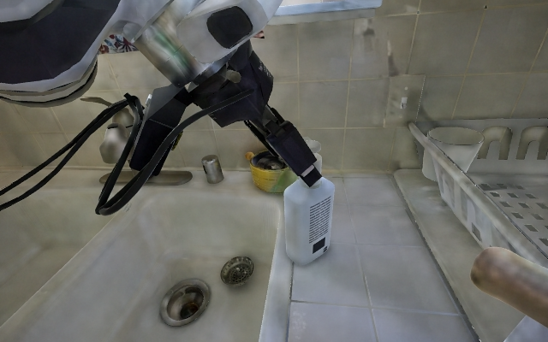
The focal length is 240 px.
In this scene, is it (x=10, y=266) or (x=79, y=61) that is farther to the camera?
(x=10, y=266)

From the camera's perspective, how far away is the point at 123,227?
561mm

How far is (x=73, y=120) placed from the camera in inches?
26.49

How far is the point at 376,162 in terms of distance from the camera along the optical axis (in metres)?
0.611

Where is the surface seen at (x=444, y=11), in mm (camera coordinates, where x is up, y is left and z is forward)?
(289, -309, 443)

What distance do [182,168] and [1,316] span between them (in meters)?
0.524

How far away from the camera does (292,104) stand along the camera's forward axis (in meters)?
0.567

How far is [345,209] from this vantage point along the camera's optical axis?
512 mm

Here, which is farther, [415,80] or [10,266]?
[10,266]

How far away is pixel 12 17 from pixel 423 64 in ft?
1.908

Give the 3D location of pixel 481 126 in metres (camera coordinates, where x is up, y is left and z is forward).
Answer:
(0.097, -0.447, 0.526)

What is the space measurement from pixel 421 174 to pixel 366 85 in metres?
0.260

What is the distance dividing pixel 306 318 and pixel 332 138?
398mm

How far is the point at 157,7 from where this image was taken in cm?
16.7

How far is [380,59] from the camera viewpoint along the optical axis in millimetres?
495

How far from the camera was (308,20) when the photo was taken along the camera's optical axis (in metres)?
0.468

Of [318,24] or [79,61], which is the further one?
[318,24]
